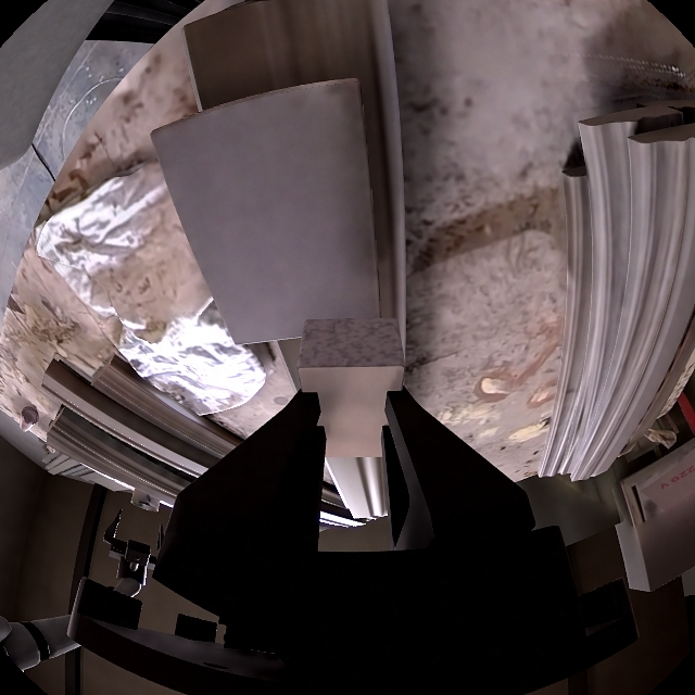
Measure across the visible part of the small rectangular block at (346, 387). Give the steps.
Physical size ≈ 3.0 cm
Opposite edges: (301, 387), (402, 387)
Apparent size = 402 - 301 = 101 px
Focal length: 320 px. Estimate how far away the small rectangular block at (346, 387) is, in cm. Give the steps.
Distance = focal length * physical size / apparent size = 320 * 3.0 / 101 = 9.5 cm
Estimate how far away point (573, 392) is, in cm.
29.7
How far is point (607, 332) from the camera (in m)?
0.20
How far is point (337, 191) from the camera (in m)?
0.09
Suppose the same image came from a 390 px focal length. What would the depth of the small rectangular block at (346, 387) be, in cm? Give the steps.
Distance = focal length * physical size / apparent size = 390 * 3.0 / 101 = 11.6 cm
